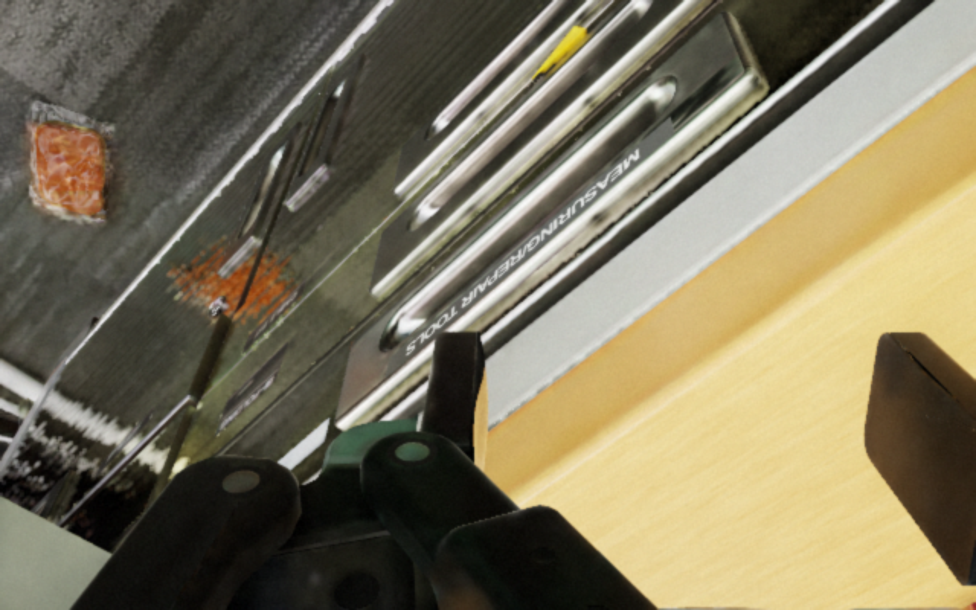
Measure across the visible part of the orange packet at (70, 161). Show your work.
True size ≈ 10.5 cm
Edges: (30, 159), (111, 164)
Apparent size = √((111 − 30)² + (164 − 159)²) = 81 px
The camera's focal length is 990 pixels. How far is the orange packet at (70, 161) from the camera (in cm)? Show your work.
Depth = focal length × true size ÷ apparent size = 990 × 10.5 ÷ 81 = 128.3 cm
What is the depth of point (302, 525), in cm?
10.9
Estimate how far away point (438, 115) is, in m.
0.542
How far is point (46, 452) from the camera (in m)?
0.970
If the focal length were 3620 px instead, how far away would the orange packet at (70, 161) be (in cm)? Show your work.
Depth = focal length × true size ÷ apparent size = 3620 × 10.5 ÷ 81 = 469.3 cm
